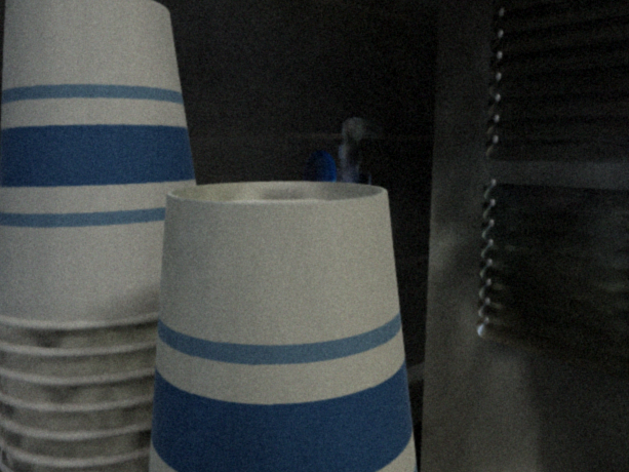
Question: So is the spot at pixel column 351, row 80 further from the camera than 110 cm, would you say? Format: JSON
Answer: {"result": false}

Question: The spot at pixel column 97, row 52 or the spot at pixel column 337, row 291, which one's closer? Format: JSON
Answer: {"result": "spot at pixel column 337, row 291"}

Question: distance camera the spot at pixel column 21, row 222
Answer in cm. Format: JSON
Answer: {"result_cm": 19.9}

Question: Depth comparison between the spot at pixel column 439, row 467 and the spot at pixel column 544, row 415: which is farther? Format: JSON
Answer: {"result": "spot at pixel column 439, row 467"}

